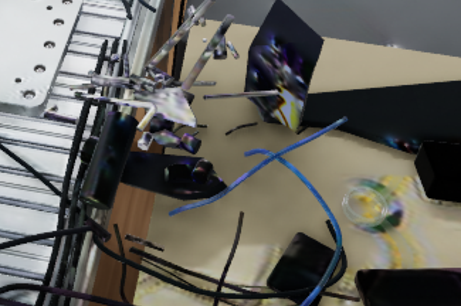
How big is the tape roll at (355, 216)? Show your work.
True size ≈ 4.7 cm
Edges: (344, 196), (384, 216)
Size in pixels = √((384 − 344)² + (216 − 196)²) = 45 px
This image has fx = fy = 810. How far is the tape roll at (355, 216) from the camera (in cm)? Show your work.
Distance = focal length × true size / size in pixels = 810 × 4.7 / 45 = 84.6 cm
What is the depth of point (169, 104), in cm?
88.0
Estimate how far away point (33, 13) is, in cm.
106.1
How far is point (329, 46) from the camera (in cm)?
111.3
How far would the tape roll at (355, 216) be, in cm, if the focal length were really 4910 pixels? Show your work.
Distance = focal length × true size / size in pixels = 4910 × 4.7 / 45 = 512.8 cm
